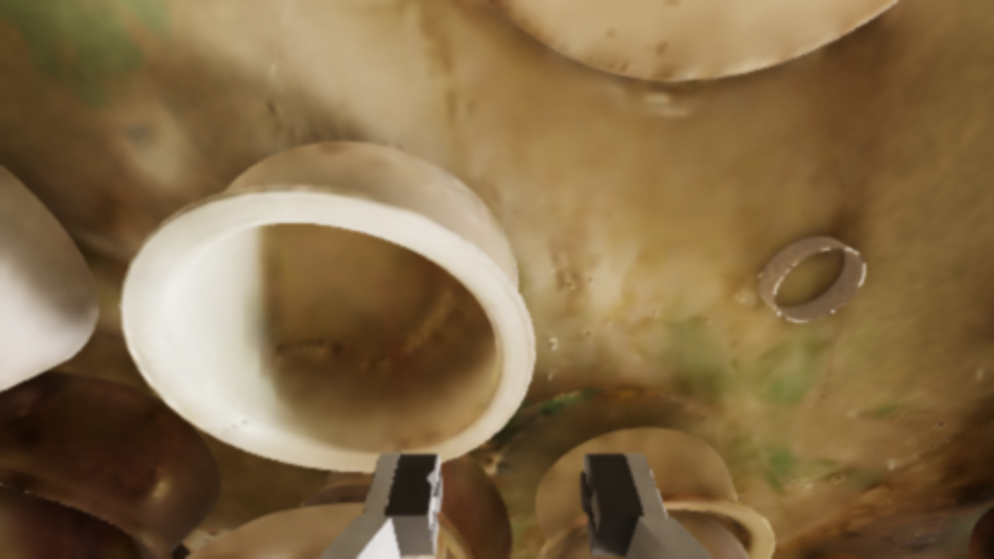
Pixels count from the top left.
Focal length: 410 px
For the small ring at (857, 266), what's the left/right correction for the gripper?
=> 184 mm to the right or so.
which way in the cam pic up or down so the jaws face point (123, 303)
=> Direction: up.
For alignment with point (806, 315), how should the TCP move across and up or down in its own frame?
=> Move the gripper 169 mm to the right and 37 mm down.
